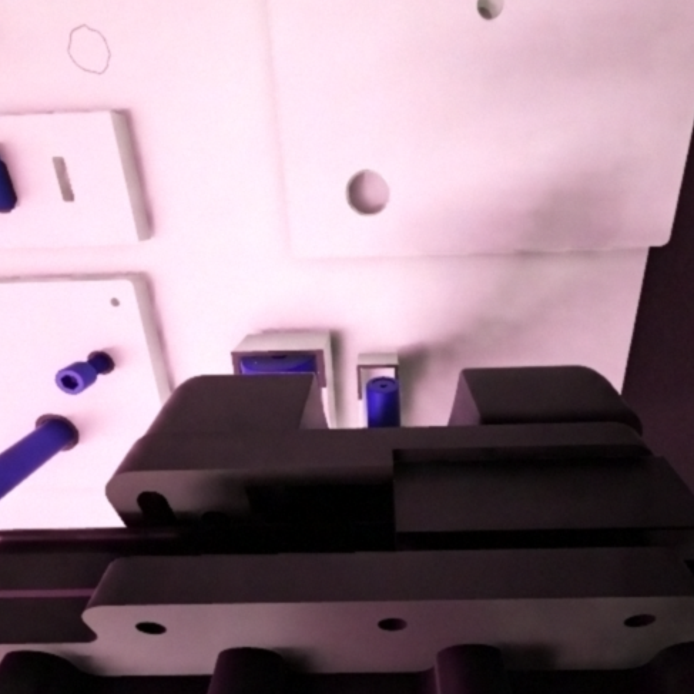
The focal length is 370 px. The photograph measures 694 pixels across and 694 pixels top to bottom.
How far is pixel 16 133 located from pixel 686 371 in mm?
314

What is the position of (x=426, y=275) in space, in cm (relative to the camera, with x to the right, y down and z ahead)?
(3.6, -3.3, 16.1)

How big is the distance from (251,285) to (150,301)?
0.160 ft

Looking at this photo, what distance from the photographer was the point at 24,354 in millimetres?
184

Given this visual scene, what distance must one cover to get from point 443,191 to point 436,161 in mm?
11

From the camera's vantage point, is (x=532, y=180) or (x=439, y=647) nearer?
(x=439, y=647)

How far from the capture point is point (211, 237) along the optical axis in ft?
0.533

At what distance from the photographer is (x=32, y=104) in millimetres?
147

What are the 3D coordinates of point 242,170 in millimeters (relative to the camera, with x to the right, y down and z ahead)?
(-43, -75, 150)

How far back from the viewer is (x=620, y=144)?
0.121 metres

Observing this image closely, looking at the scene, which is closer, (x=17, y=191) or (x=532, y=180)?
(x=532, y=180)

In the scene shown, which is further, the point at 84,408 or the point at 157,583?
the point at 84,408

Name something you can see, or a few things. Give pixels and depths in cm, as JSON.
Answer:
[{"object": "blue cylinder", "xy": [32, 451], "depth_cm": 18.2}, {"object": "small blue fastener", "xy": [81, 378], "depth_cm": 16.5}, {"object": "thin blue rod", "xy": [378, 406], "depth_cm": 14.7}]

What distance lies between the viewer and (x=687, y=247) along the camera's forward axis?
15.1cm

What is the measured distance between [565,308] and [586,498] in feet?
0.494

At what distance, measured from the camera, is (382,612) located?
31 millimetres

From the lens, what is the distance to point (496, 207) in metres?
0.134

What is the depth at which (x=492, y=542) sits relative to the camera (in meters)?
0.035
